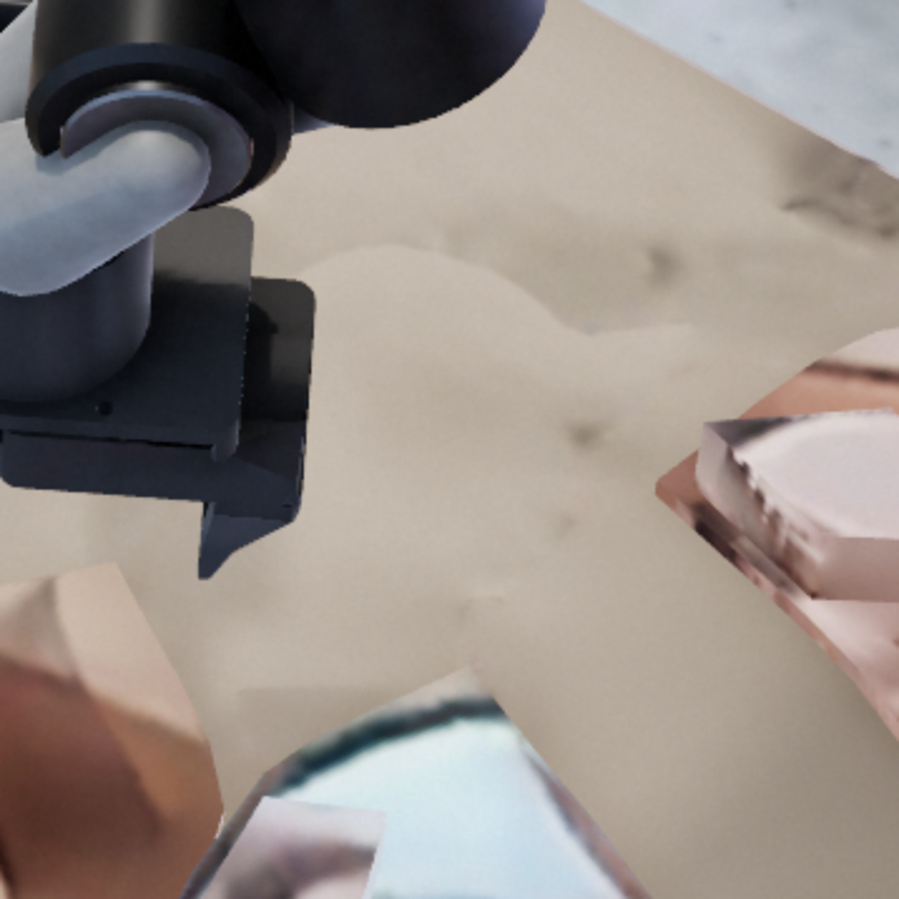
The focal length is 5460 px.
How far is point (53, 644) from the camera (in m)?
1.393
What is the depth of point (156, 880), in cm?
134.4
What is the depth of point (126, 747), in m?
1.372
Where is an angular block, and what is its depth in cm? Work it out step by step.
Location: (839, 513)
Opposite edges: (837, 599), (845, 412)
Size in the image = sqrt((845 - 837)**2 + (599 - 412)**2) = 187 px
Real size ~ 5.0 cm
Distance = focal length * real size / size in the image = 5460 * 5.0 / 187 = 146.0 cm
